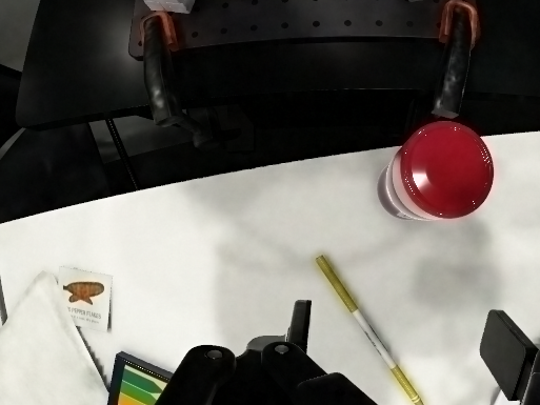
how far forward along the tool axis is the white napkin at [13, 382] relative to the finger tips
A rough figure will do.

11 centimetres

You're trying to reach the small printed rectangle. Move left or right?

left

how far should the hand go to the side and up or down to be in front of the white napkin at [13, 382]
A rough figure will do.

37 centimetres to the left, 16 centimetres down

how much further forward from fingertips to the small printed rectangle
A rough figure will do.

14 centimetres

Do you need to move left to be aligned with the spot at pixel [331, 4]?

yes

In the gripper's own frame, where vertically is the spot at pixel [331, 4] compared with the gripper's line of pointing? A rough figure will do.

19 centimetres up

